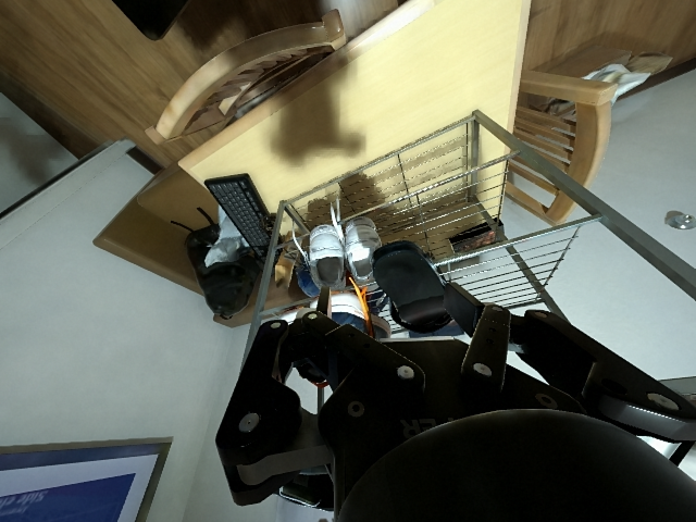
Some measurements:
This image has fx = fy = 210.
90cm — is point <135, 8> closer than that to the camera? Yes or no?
yes

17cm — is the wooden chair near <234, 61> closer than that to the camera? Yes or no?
no

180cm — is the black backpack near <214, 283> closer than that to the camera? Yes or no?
yes

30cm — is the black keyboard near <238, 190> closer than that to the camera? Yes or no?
no

